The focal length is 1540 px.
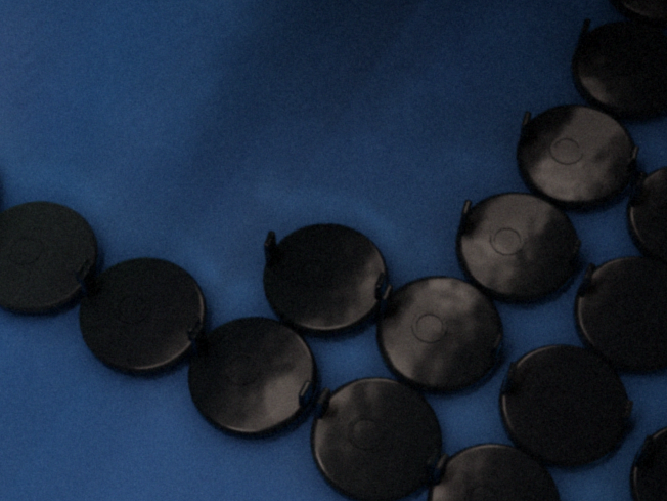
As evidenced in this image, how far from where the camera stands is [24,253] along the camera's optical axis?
0.908ft

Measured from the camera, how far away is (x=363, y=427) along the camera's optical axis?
0.261m

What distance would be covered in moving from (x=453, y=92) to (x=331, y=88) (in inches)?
0.93

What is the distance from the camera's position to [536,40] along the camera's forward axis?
304mm

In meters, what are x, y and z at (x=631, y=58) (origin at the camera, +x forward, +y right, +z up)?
(0.297, 0.058, 0.037)

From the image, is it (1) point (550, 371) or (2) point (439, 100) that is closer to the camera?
(1) point (550, 371)

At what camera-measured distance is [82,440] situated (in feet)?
0.868

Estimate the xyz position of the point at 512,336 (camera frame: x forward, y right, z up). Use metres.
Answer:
(0.274, 0.032, -0.015)

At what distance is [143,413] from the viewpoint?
0.267m

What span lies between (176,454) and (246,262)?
0.126 feet

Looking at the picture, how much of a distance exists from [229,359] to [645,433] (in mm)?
73

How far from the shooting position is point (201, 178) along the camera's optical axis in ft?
0.947

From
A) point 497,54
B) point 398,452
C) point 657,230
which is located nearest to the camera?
point 398,452

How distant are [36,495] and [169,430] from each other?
0.025 metres

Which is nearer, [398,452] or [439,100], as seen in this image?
[398,452]

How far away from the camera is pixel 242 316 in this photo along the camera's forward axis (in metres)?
0.276

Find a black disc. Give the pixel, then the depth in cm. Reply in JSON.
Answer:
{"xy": [448, 349], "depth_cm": 26.8}

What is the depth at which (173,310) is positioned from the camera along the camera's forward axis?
27.2cm
